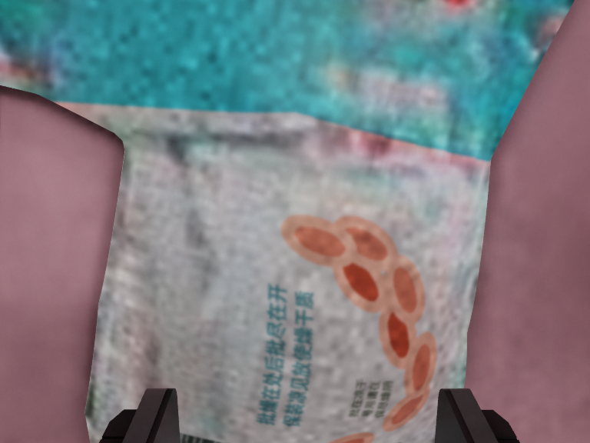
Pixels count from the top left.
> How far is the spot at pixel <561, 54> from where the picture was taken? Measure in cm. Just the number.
18.3
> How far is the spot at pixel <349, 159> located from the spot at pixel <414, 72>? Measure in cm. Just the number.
3.2
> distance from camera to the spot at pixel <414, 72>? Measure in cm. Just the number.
17.3
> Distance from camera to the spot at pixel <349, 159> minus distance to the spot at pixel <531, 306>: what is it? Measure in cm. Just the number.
-3.4
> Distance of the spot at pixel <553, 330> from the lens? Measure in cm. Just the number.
21.0
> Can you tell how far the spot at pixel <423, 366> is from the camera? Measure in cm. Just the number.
19.1
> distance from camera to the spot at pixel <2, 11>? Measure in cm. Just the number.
17.0
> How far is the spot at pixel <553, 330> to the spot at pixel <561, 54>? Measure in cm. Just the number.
9.5
